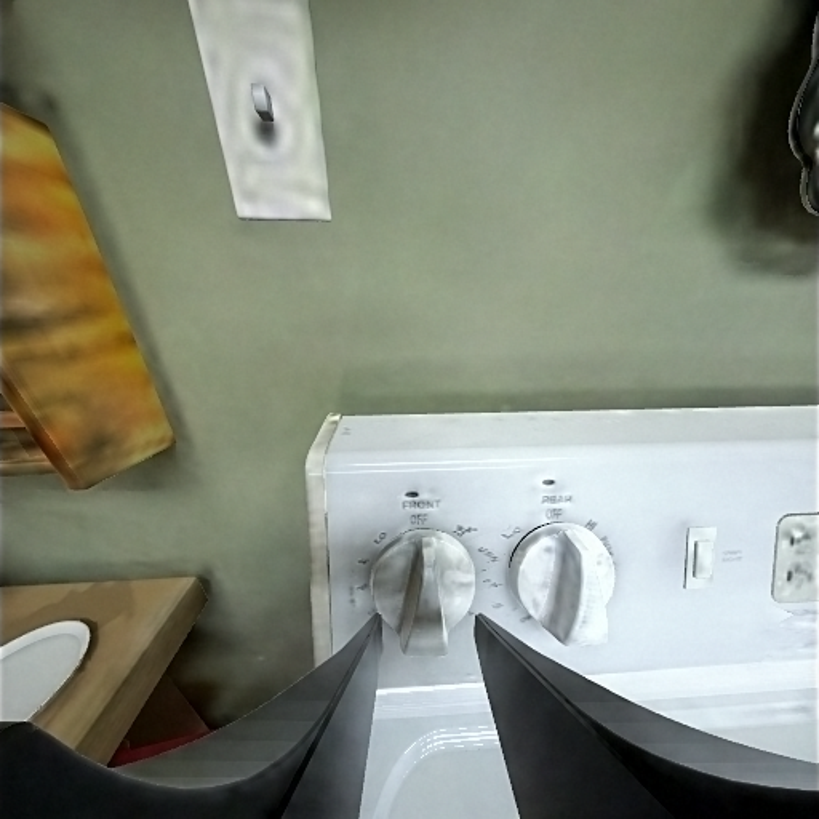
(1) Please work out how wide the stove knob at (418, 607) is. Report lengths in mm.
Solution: 51 millimeters
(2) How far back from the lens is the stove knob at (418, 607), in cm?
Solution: 10.7 centimeters
